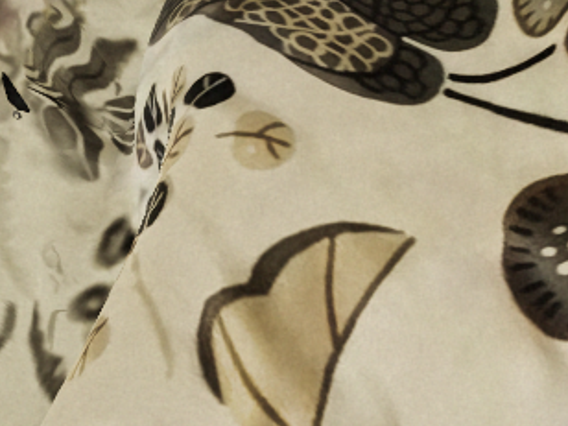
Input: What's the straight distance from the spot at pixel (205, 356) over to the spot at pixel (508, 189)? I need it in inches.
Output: About 4.0 inches.
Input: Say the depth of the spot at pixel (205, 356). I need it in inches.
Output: About 7.7 inches.
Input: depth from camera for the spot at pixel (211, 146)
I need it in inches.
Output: About 9.0 inches.
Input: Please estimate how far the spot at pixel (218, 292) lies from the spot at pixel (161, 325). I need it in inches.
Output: About 0.7 inches.
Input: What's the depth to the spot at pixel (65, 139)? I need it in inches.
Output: About 14.0 inches.
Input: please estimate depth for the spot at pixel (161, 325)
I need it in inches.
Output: About 7.9 inches.
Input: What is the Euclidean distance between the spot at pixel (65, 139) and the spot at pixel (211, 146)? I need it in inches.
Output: About 5.8 inches.
